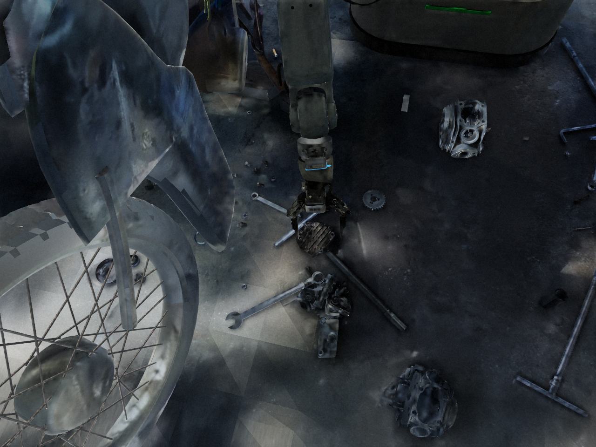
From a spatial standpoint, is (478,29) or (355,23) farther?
(355,23)

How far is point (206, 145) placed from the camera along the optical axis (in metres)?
0.62

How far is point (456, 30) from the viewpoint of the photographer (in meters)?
1.11

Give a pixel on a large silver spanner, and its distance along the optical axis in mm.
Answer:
(287, 293), 967 mm

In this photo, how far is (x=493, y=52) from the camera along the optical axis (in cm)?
114.9

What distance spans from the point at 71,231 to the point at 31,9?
246 mm

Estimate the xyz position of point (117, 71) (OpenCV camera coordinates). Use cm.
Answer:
(-17.4, -14.6, 40.9)

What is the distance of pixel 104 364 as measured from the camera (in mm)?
607

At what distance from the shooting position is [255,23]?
3.570 ft

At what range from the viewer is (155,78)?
1.543ft

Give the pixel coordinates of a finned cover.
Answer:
(317, 238)

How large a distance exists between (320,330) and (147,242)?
1.505ft

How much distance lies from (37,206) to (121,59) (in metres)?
0.20

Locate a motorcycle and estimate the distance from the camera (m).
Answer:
(102,143), 0.405 m

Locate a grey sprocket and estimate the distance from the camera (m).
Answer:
(365,199), 1.084 m

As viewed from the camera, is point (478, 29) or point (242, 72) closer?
point (242, 72)

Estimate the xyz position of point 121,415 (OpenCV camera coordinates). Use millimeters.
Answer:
(-325, 353, 781)

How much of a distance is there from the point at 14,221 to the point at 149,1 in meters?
0.29

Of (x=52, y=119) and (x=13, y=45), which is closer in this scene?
(x=13, y=45)

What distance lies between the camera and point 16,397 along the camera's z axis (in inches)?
21.64

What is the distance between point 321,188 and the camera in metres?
0.94

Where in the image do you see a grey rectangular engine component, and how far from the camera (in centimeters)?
(330, 328), 93.6 centimeters
